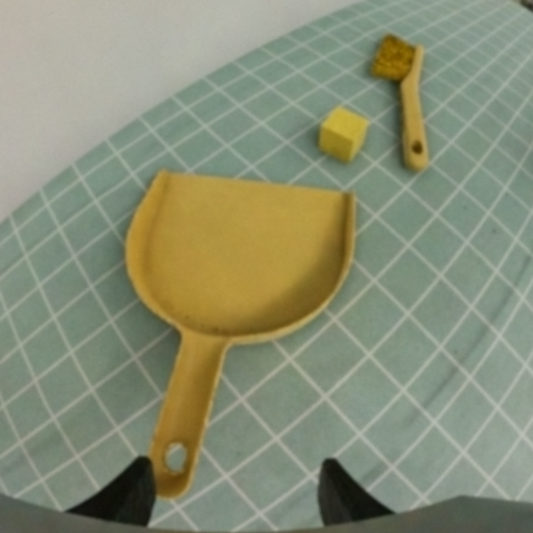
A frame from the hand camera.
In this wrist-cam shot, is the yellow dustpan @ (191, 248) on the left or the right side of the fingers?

Should be left.

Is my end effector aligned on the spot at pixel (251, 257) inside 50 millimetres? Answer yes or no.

no

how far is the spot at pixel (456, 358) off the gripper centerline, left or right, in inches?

Best guess: 6.7 inches to the right.

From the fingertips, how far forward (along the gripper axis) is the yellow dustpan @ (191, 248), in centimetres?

18.2 centimetres from the fingertips.

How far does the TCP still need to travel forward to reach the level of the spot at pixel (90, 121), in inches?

9.1 inches forward.

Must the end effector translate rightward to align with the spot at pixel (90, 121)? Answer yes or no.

no

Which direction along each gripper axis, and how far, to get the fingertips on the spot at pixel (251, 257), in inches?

It's 0.3 inches to the right, 2.8 inches up and 6.8 inches forward in the gripper's frame.

